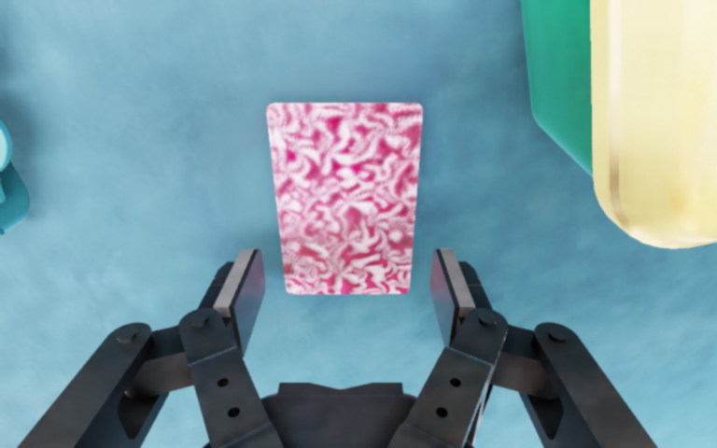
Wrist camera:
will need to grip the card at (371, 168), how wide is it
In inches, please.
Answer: Roughly 2.2 in
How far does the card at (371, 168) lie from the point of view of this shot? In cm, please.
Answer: Roughly 15.3 cm
